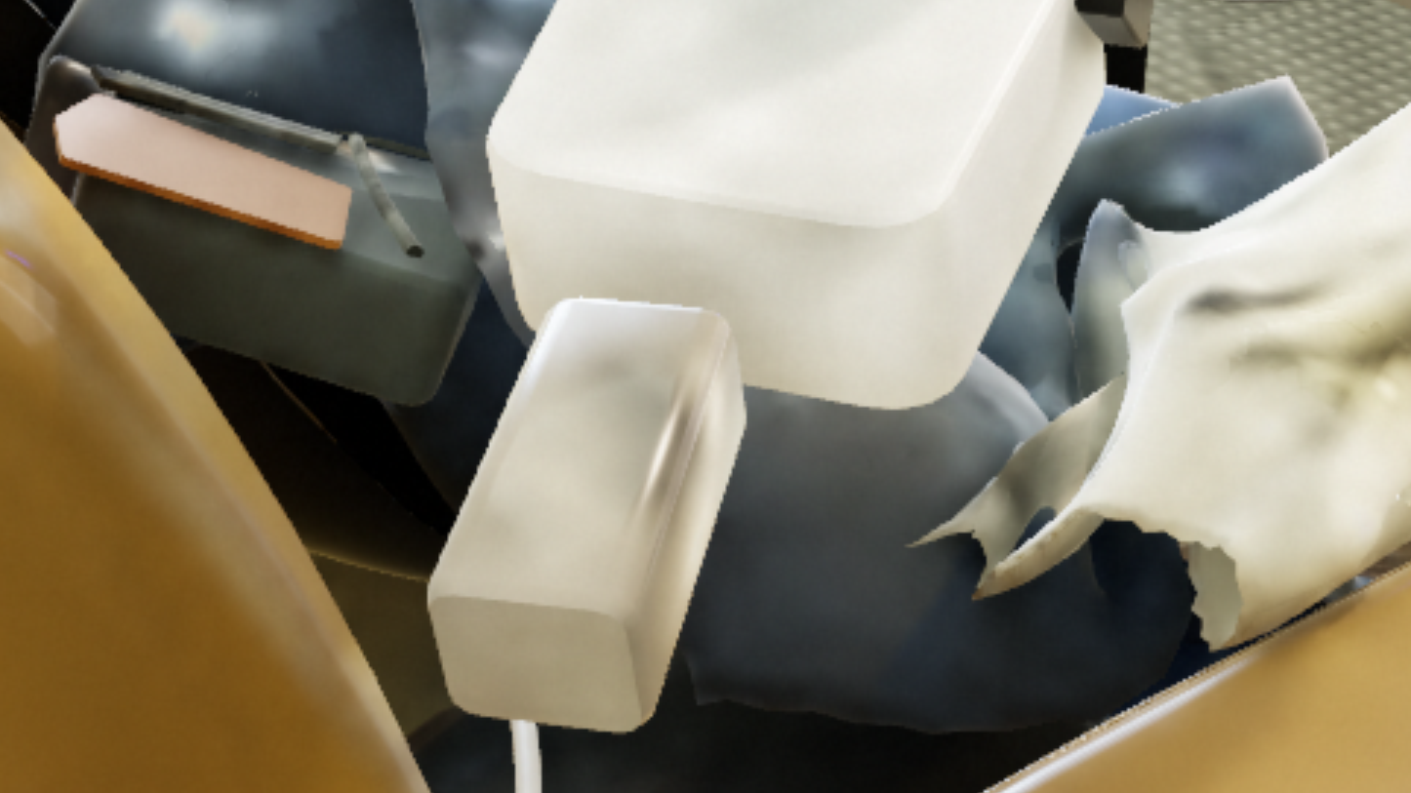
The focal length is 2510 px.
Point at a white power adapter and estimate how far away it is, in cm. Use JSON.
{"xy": [906, 57], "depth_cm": 33.2}
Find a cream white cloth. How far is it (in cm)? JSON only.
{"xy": [1342, 364], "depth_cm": 51.2}
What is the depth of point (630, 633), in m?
0.261
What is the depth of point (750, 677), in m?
0.527
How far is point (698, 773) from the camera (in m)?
0.554
